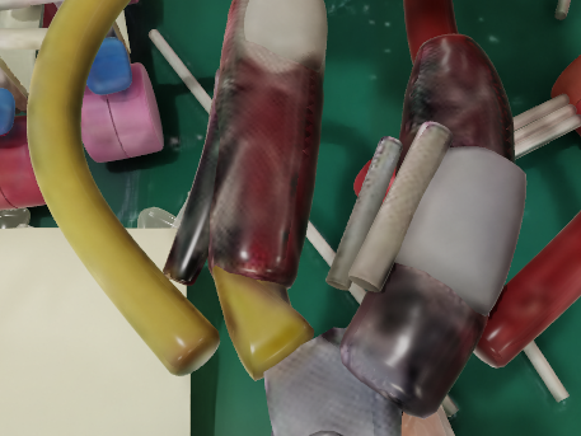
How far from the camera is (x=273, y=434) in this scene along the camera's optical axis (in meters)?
0.102

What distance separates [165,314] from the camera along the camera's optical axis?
0.110 meters

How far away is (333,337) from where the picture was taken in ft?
0.356

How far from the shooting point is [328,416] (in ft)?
0.335

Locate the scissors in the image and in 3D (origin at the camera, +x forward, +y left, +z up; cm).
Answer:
(434, 287), at (10.2, -2.3, -1.1)

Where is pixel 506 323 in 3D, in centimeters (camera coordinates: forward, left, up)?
(10.8, -3.6, -1.8)

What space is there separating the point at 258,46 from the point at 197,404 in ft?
0.450

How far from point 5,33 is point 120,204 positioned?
2.90 inches

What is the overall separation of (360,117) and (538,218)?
7.9 centimetres

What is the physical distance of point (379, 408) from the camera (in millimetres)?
102

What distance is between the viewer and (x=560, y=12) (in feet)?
0.910

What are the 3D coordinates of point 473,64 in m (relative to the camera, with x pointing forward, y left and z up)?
(0.122, -0.033, 0.028)

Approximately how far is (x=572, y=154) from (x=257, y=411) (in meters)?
0.155

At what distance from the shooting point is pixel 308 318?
23.1 centimetres

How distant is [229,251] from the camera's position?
11.1cm
